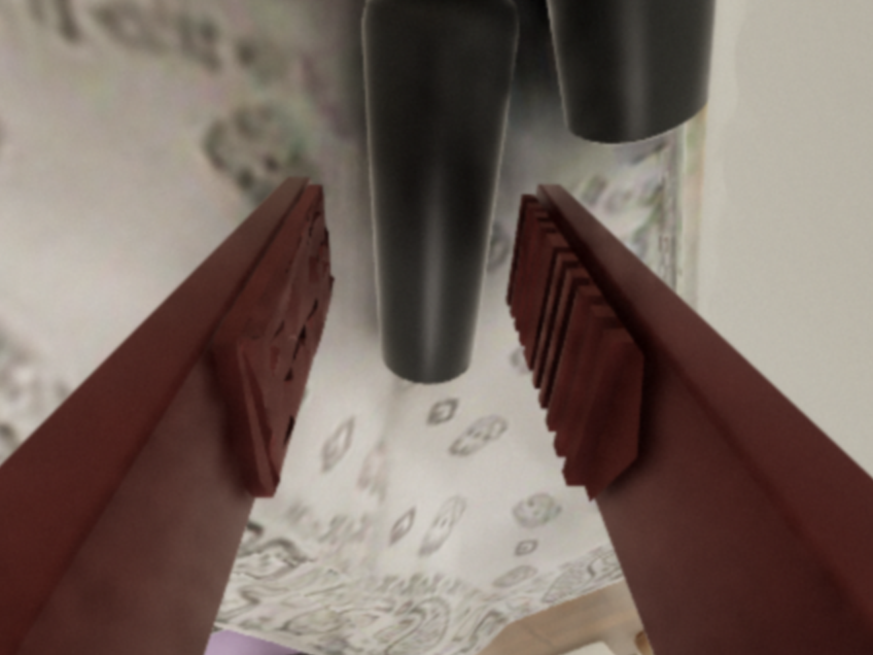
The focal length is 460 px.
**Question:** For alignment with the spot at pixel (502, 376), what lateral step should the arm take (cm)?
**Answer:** For the spot at pixel (502, 376): 2.5cm right.

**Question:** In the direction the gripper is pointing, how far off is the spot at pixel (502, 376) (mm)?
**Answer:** That'd be 35mm.

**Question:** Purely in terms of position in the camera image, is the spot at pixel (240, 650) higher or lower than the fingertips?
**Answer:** The spot at pixel (240, 650) is lower in the camera image.

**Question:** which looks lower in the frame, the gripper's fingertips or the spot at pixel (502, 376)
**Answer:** The spot at pixel (502, 376) is lower in the frame.

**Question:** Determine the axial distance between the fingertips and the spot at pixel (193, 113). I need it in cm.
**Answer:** 1.0cm or so.

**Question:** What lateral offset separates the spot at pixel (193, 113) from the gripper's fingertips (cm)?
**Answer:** Roughly 3.8cm left for the spot at pixel (193, 113).

